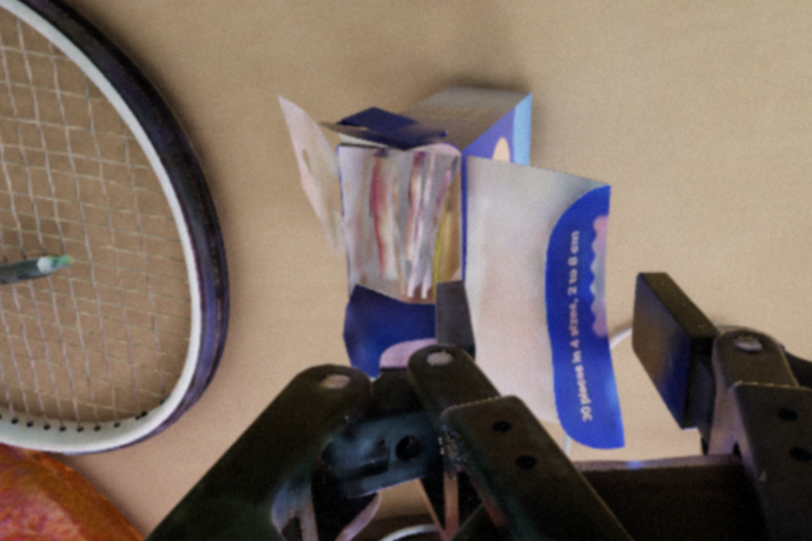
(1) how much do we translate the arm in the plane at right angles to the fingers to target the white cable at (x=386, y=540)
(in cm) Format: JSON Positive means right and up.
Solution: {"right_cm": -5.0, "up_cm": -16.4}
(2) Would point (x=303, y=136) remain out ahead of the end effector after it moves 6 centimetres forward? Format: JSON
Solution: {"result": false}
(3) What's the approach-axis offset to the white cable at (x=386, y=540) from the fingertips? (in cm) Format: JSON
Solution: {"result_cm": 9.6}
(4) left or right for point (x=303, y=136)
Format: JSON
Solution: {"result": "left"}
(5) Along the gripper's axis, how far is point (x=251, y=316) ahead of the jaws? (in cm) Format: JSON
Solution: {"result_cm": 16.1}
(6) How far do I shift left or right to line up with point (x=251, y=316)? (in cm) Format: JSON Positive means right.
Solution: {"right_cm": -11.8}
